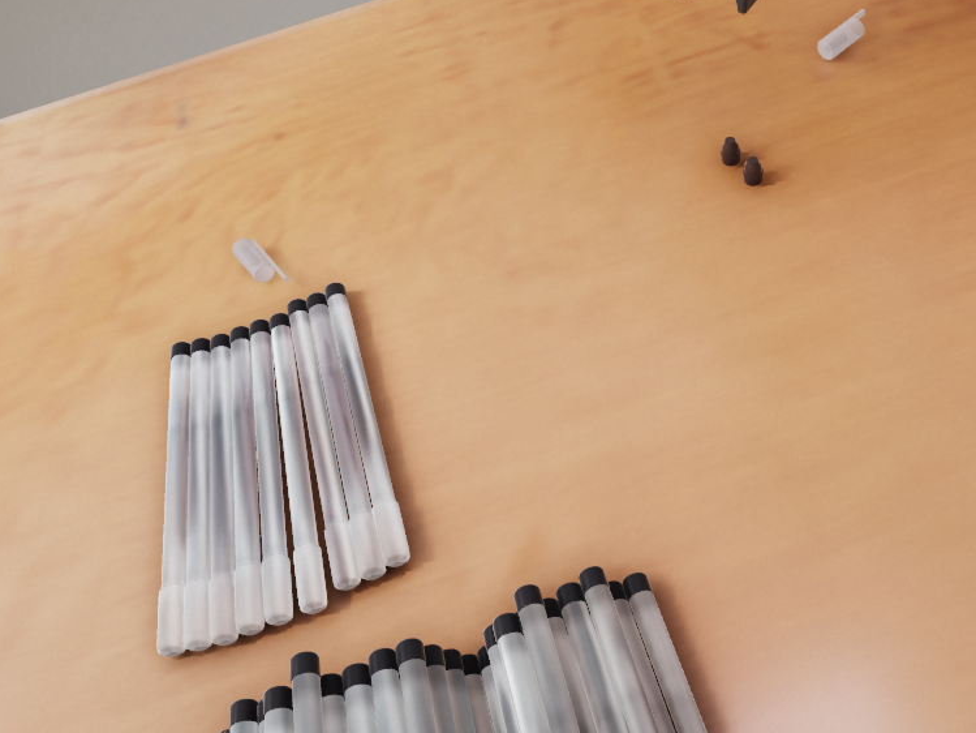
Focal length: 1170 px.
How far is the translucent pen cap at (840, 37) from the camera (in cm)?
57.4
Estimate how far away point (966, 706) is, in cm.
37.4
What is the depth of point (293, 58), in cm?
65.0
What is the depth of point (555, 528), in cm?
43.7
